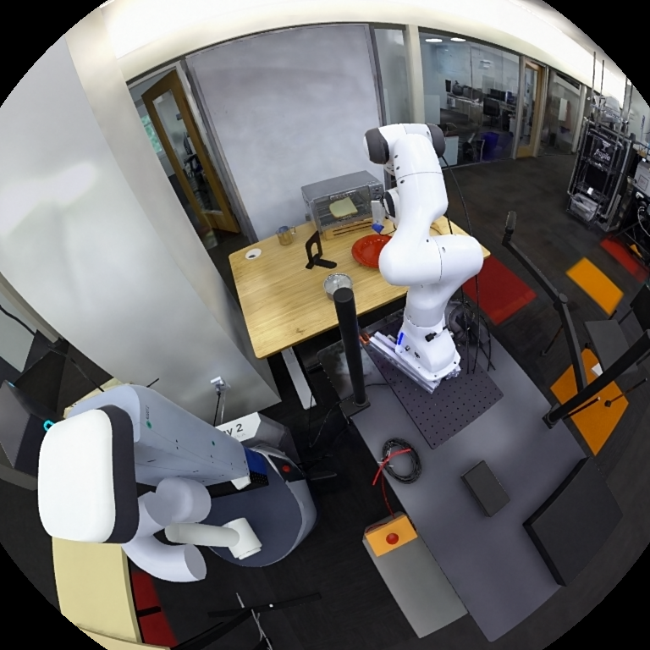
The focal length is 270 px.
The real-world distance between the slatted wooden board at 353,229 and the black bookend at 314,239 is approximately 29.1 cm.
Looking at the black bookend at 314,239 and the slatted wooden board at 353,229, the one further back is the slatted wooden board.
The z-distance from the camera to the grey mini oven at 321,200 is 119.6 cm.
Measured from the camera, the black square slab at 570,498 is 42.9 cm away.
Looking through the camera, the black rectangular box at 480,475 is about 58.1 cm away.
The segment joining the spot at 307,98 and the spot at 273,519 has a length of 208.7 cm.
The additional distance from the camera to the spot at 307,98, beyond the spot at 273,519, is 18.3 cm.
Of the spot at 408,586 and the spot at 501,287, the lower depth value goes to the spot at 408,586.
